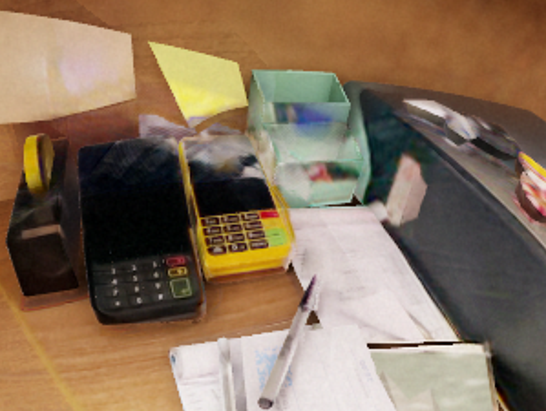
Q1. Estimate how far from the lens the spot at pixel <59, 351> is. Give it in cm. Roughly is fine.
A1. Roughly 19cm.

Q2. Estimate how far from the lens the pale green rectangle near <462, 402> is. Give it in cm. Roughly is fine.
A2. Roughly 19cm.

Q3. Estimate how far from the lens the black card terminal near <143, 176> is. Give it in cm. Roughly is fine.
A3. Roughly 27cm.

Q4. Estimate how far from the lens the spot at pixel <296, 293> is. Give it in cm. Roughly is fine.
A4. Roughly 27cm.

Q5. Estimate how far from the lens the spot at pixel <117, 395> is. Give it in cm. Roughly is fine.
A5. Roughly 18cm.

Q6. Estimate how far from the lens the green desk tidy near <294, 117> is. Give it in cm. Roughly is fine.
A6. Roughly 34cm.

